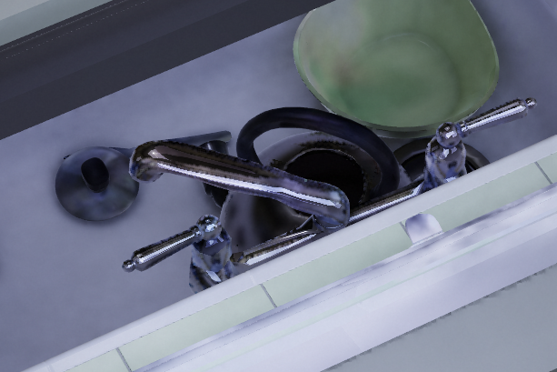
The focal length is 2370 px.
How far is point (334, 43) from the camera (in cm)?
228.4
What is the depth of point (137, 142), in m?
2.26
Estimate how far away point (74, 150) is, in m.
2.25
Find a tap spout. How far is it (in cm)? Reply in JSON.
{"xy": [158, 152], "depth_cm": 177.8}
